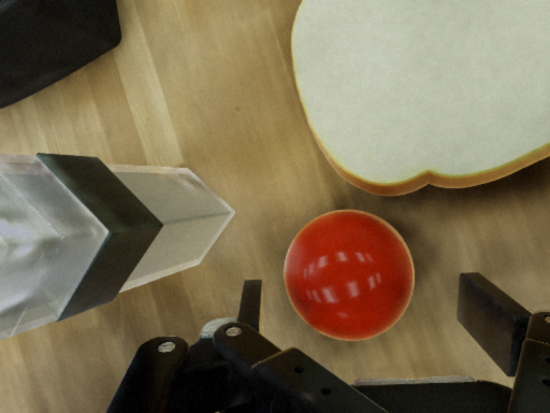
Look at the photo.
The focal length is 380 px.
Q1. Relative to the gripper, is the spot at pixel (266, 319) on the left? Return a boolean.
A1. true

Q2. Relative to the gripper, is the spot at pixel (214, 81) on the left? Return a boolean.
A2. true

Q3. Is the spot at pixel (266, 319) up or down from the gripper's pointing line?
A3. down

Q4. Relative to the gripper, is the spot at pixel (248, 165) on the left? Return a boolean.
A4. true

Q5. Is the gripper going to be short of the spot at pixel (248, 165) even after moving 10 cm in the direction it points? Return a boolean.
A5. false

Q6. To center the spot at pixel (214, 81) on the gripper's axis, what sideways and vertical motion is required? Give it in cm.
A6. 7 cm left, then 9 cm up

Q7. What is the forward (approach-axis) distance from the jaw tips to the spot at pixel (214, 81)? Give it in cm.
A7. approximately 8 cm

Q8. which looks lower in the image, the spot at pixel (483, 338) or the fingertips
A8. the spot at pixel (483, 338)

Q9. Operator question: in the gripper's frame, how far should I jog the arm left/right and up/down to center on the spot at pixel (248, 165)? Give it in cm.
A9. 5 cm left, then 4 cm up

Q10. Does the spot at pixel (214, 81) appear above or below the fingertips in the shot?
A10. above

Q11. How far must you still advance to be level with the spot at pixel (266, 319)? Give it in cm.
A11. approximately 5 cm

